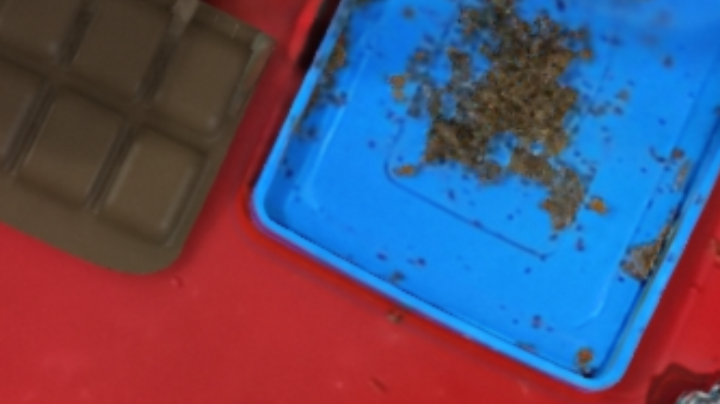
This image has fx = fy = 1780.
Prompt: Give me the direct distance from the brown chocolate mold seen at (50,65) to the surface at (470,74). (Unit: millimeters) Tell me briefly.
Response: Just about 165 millimetres.

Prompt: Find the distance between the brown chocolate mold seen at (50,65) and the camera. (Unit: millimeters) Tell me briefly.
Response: Estimated at 682 millimetres.

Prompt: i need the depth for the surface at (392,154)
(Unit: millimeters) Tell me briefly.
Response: The surface at (392,154) sits about 701 millimetres away.

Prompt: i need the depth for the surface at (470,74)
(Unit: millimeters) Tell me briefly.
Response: Estimated at 708 millimetres.

